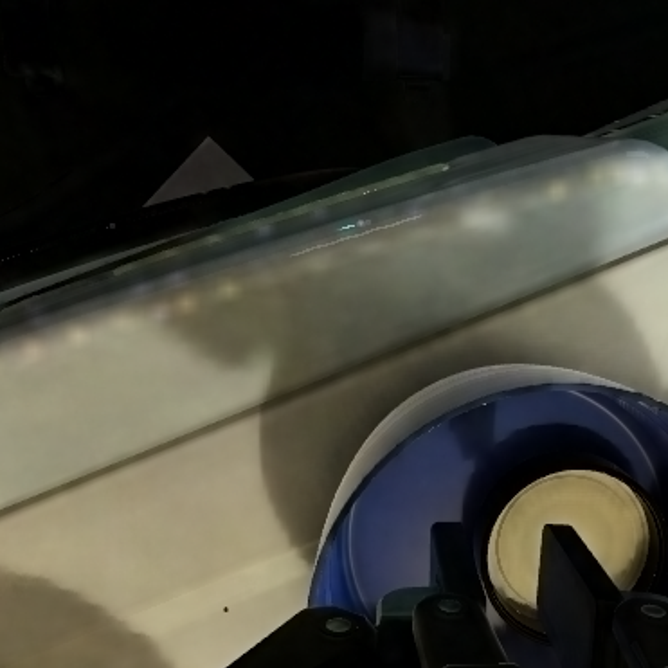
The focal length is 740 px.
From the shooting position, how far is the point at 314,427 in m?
0.199

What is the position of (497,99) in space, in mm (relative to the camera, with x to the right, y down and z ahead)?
(268, -381, 1176)

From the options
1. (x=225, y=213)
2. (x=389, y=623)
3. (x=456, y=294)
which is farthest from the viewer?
(x=225, y=213)

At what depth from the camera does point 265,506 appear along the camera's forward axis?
0.202m

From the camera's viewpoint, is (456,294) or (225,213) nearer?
(456,294)

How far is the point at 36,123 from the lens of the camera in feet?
3.940

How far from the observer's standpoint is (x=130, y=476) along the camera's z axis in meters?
0.202

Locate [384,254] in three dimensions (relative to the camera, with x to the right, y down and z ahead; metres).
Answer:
(0.014, -0.021, 0.192)

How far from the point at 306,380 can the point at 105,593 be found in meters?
0.080

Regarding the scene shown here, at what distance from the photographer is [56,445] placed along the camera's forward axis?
0.201 m

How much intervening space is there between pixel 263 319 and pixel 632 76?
3.842 ft

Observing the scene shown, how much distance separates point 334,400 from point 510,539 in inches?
2.38

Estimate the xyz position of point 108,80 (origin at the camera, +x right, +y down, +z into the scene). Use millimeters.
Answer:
(-353, -402, 1189)

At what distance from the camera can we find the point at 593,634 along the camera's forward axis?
0.412 feet

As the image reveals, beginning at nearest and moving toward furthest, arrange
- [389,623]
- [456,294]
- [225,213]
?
[389,623] → [456,294] → [225,213]

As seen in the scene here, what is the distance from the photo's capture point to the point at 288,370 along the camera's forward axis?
7.76 inches

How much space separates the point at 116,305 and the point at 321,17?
1088 mm

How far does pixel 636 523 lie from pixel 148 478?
0.434 ft

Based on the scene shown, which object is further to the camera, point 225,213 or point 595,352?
point 225,213

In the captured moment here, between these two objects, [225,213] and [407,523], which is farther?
[225,213]

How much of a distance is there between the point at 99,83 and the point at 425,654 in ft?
4.039

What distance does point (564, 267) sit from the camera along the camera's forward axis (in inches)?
7.54

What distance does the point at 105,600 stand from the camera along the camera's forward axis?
0.678 ft
